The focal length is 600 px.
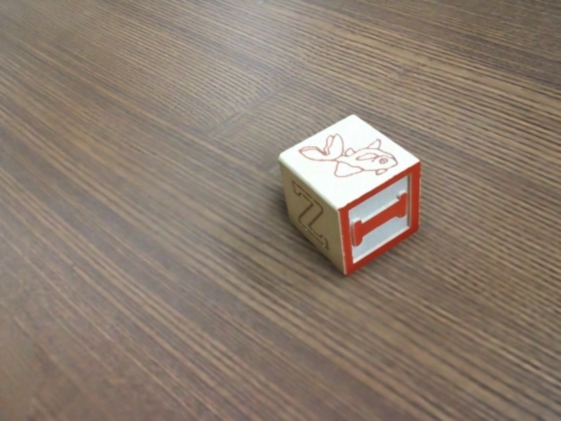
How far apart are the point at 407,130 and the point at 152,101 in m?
0.113

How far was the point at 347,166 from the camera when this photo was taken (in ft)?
0.563

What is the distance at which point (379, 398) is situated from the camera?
15.3 cm

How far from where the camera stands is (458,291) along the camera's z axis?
0.172 meters

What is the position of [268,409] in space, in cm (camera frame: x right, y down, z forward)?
(-0.3, 5.1, 15.6)

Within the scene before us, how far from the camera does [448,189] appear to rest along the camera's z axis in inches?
7.92

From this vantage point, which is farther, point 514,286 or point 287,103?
point 287,103

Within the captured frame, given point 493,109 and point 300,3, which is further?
point 300,3

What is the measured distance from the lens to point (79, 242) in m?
0.209

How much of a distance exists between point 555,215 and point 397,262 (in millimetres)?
52

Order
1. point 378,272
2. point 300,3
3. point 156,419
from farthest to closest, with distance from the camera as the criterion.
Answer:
point 300,3, point 378,272, point 156,419

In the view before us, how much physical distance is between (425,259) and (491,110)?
77 mm

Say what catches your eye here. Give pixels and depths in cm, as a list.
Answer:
- white block (357, 172): 16.9 cm

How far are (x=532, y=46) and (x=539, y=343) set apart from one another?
0.476 ft

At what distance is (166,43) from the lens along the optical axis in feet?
0.984

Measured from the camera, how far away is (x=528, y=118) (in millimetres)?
221

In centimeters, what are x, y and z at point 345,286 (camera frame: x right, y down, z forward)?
(1.9, 2.3, 17.9)

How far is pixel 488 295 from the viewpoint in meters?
0.170
